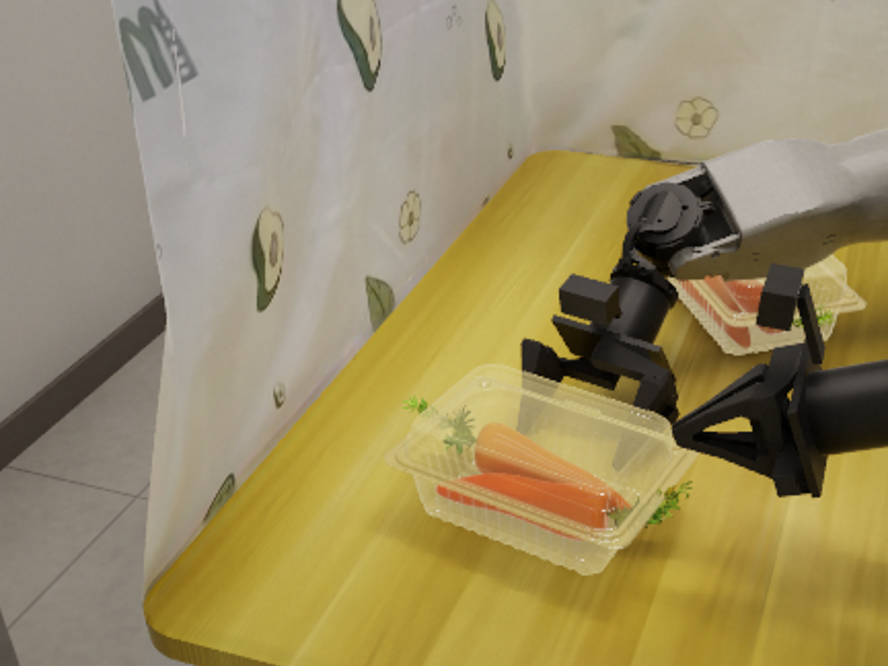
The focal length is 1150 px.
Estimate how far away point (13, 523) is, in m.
2.06
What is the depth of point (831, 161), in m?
1.02
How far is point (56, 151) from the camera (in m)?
2.17
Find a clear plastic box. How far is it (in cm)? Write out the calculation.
Pixel: (492, 436)
Edges: (417, 415), (657, 508)
Size in pixels = sqrt((657 - 417)^2 + (508 - 415)^2) = 257 px
Real size: about 19.6 cm
Distance from the camera = focal length * real size / size in pixels = 1150 * 19.6 / 257 = 87.7 cm
